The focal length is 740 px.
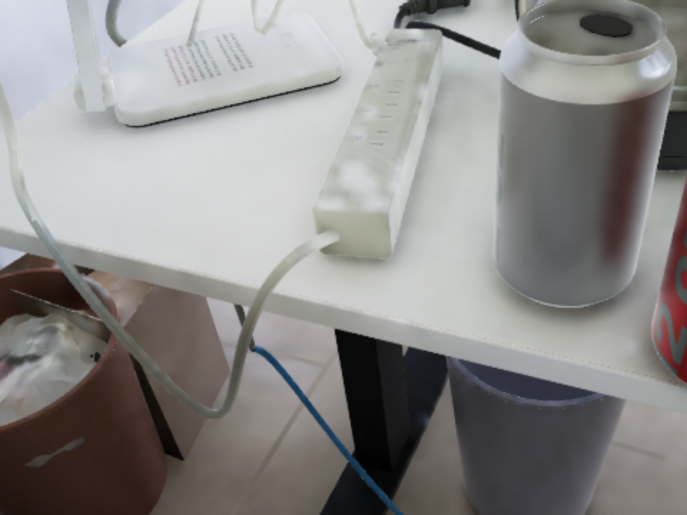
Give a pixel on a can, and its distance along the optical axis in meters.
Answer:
(548, 238), 0.300 meters

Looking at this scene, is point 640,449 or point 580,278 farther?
point 640,449

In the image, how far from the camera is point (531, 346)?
0.32m

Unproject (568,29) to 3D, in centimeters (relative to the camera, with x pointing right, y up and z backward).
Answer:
(8.6, 8.7, -27.8)

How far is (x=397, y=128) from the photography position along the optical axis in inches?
15.85

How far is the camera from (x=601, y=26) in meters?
0.28

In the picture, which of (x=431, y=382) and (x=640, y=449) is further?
(x=431, y=382)

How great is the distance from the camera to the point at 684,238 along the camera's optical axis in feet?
0.84

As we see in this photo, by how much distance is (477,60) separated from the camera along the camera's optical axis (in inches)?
20.49

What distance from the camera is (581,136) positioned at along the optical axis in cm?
26.4

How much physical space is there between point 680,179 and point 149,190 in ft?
0.98

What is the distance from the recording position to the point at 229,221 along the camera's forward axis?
1.335 ft

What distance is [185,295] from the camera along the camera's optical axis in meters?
1.14

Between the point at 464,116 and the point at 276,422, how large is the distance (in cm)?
86.8

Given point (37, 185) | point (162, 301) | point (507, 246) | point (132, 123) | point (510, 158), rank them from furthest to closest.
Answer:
point (162, 301), point (132, 123), point (37, 185), point (507, 246), point (510, 158)

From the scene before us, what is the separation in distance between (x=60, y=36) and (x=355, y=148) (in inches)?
43.05

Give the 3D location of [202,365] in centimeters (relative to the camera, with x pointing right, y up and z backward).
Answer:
(-22.9, -17.6, -122.0)

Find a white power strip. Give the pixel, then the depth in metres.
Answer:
(411,65), 0.458 metres

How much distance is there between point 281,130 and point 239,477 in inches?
32.07
